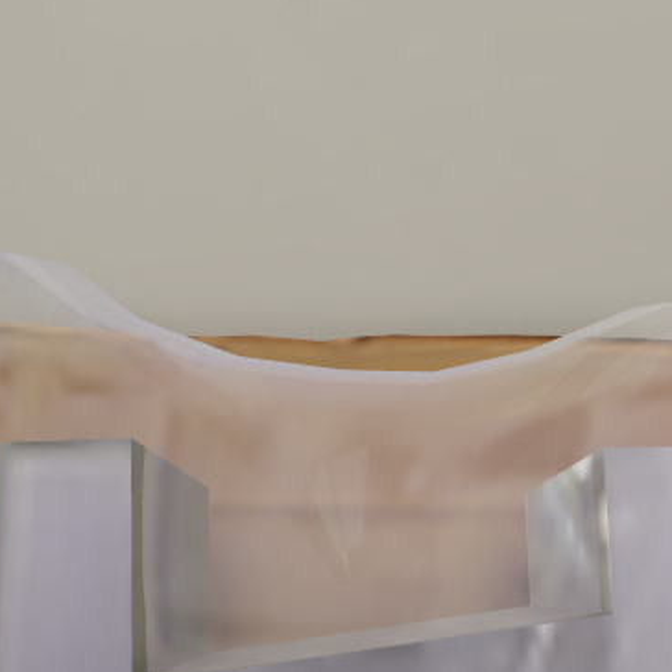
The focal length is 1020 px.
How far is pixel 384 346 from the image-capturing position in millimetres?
172

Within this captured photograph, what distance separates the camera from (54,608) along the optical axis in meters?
0.090

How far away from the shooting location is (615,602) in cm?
8.9

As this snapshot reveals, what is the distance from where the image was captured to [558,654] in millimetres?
88

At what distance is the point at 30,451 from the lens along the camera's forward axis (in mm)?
92

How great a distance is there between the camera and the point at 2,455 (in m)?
0.092

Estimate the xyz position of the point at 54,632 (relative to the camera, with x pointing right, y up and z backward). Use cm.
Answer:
(-2.4, -2.5, -8.9)

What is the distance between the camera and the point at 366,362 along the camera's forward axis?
0.170 metres

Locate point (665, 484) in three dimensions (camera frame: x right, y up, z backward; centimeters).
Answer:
(2.9, -1.3, -9.1)

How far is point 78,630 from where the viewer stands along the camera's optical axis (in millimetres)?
90

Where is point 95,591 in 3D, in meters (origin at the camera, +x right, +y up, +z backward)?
(-0.021, -0.022, -0.090)

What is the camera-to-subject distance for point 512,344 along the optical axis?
6.72 inches
